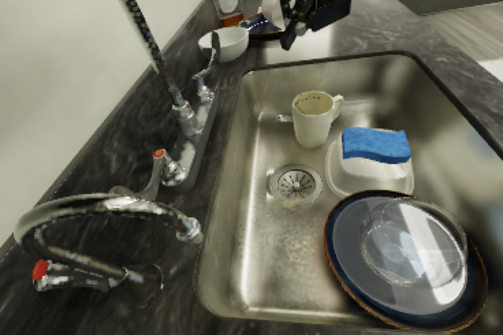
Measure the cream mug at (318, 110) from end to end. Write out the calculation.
True span ≈ 12.8 cm
Edge pixels: (318, 91), (318, 145)
Apparent span = 145 - 91 = 54 px
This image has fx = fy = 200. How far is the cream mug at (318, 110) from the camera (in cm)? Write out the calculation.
Distance = focal length × true span / apparent span = 200 × 12.8 / 54 = 47.4 cm
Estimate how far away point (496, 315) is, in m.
0.272
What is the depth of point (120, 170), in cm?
27.8
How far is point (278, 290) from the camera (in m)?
0.335
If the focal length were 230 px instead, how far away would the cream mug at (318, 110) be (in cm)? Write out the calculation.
Distance = focal length × true span / apparent span = 230 × 12.8 / 54 = 54.5 cm
